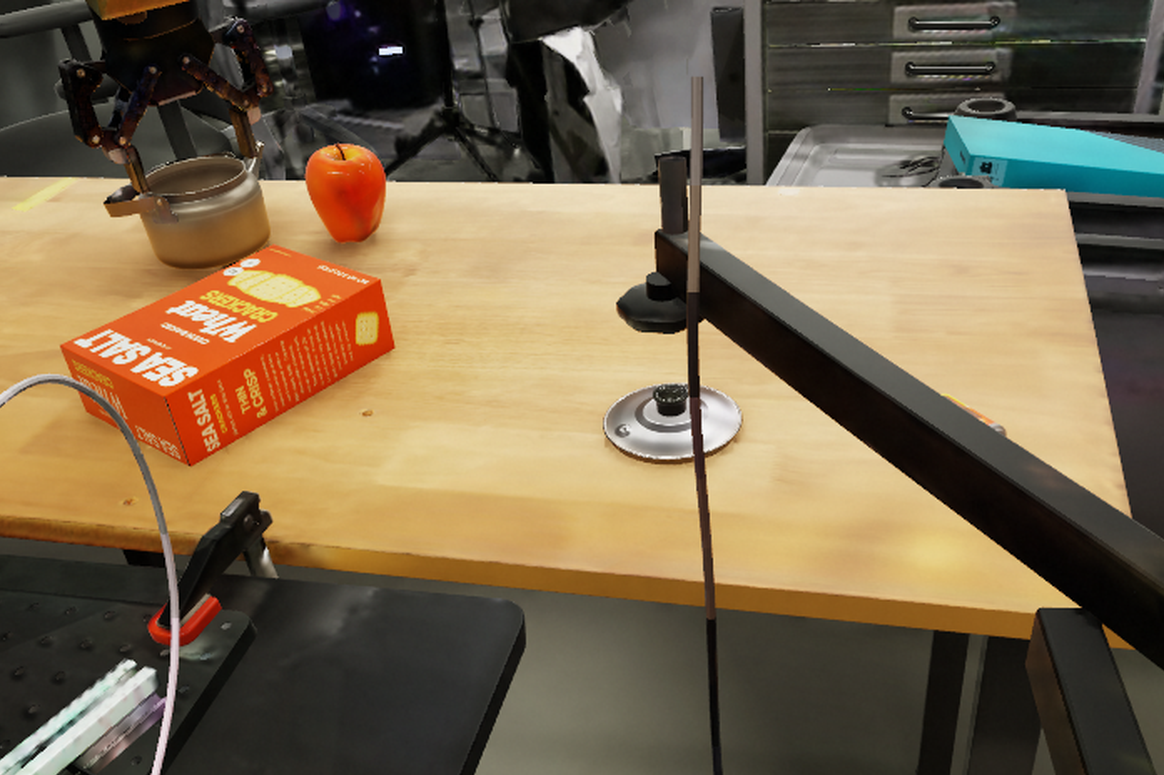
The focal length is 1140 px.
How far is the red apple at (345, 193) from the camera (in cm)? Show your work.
Real size ≈ 9.1 cm
Edge pixels: (345, 143), (345, 242)
Size in pixels = 242 - 143 = 99 px
Distance = focal length * real size / size in pixels = 1140 * 9.1 / 99 = 104.8 cm
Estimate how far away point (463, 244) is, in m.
1.074
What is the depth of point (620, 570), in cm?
67.2
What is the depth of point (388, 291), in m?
1.005
